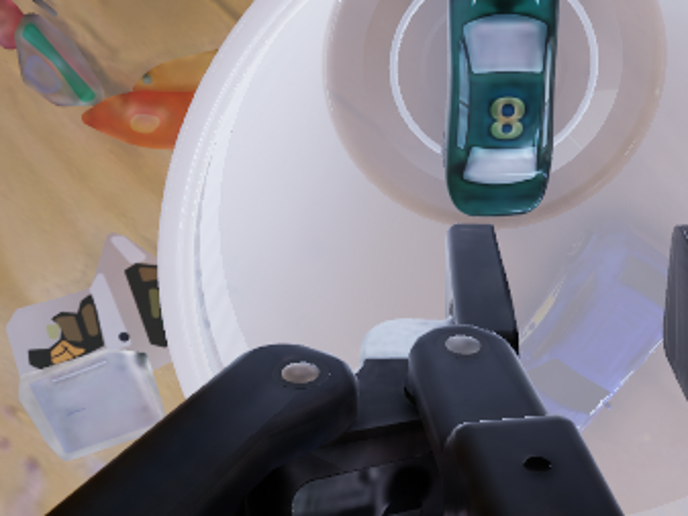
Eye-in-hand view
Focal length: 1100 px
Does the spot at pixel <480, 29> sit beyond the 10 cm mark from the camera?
Yes
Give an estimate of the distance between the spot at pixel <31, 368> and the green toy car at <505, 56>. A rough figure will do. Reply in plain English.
The Euclidean distance from the spot at pixel <31, 368> to the green toy car at <505, 56> measures 16 cm.
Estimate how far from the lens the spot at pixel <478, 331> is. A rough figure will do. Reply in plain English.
The spot at pixel <478, 331> has a depth from the camera of 13 cm.
